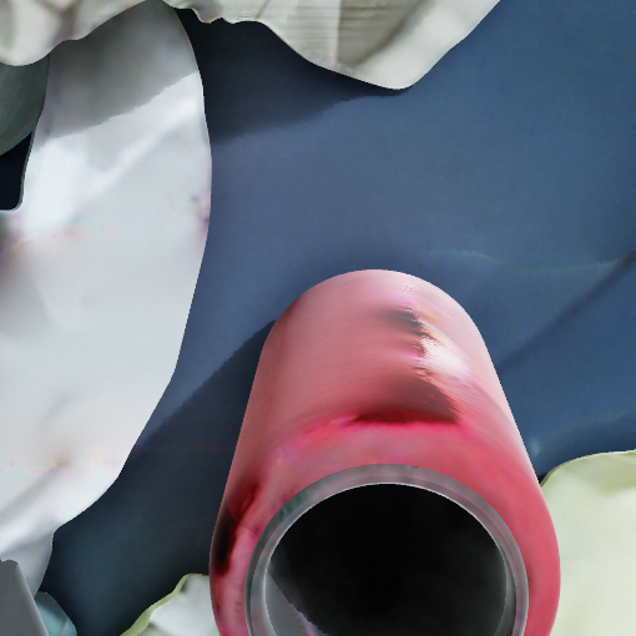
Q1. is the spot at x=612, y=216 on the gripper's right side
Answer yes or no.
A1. Yes.

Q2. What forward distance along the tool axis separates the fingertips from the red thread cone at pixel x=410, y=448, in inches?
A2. About 0.4 inches along the axis.

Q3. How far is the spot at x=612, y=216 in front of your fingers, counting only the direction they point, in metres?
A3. About 0.137 metres.

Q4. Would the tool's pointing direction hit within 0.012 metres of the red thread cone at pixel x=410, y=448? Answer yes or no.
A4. No.

